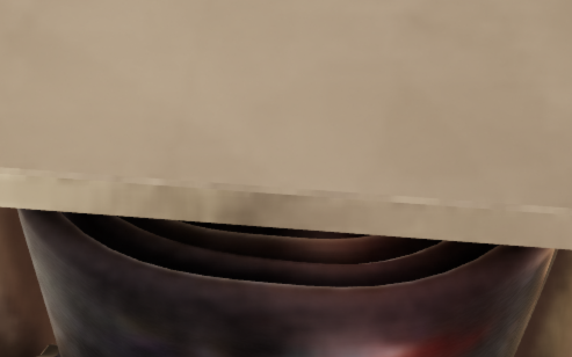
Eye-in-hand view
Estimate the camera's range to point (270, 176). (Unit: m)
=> Roughly 0.097 metres from the viewpoint.
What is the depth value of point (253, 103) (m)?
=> Around 0.105 metres.
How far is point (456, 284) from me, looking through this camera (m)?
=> Somewhere near 0.103 metres.
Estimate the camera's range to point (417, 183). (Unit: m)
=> Estimated at 0.097 metres.
